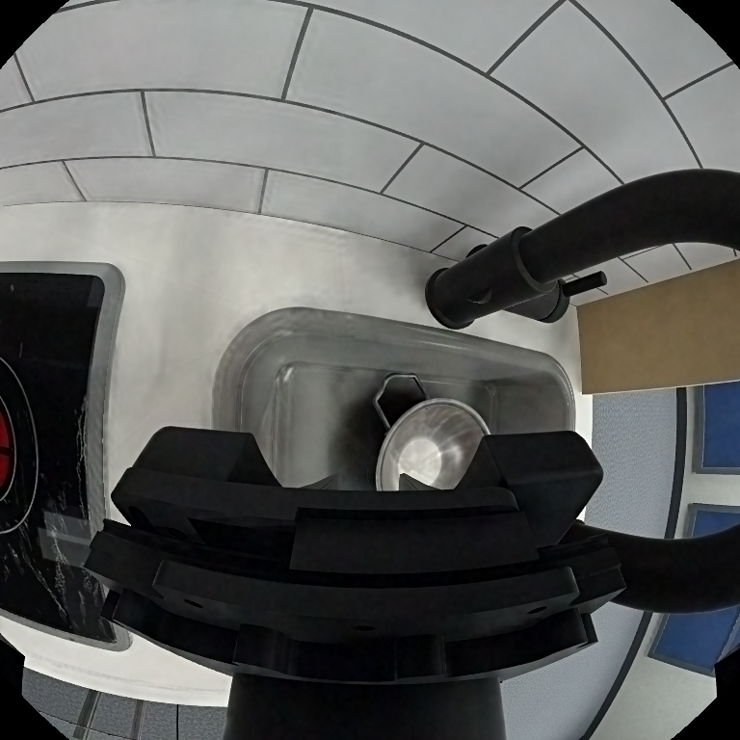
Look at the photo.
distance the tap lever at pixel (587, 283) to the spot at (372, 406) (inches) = 6.2
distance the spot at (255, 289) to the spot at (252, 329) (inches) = 0.8
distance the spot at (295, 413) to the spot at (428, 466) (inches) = 4.2
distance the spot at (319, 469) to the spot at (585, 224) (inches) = 7.8
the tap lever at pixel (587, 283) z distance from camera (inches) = 5.4
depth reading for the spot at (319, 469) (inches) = 8.2
